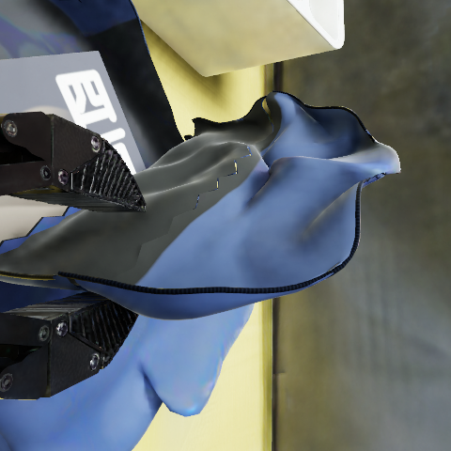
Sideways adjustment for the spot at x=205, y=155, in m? Just about 0.013 m right.
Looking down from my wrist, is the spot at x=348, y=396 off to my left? no
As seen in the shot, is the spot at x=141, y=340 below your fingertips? Yes.
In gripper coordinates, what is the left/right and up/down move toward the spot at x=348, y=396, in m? Shift 0.149 m right and 0.206 m down.
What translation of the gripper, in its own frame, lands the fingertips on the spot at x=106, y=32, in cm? It's 8.9 cm left, 19.8 cm up and 13.6 cm forward in the gripper's frame.
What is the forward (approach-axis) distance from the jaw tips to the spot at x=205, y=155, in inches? 4.1 in along the approach axis.
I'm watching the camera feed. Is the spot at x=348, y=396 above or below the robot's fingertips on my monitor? In the photo, the spot at x=348, y=396 is below the robot's fingertips.
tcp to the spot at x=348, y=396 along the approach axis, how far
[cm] Around 35.3 cm to go.
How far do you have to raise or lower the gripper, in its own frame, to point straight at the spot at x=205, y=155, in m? Move 0.073 m up.
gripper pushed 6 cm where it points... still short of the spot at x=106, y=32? yes
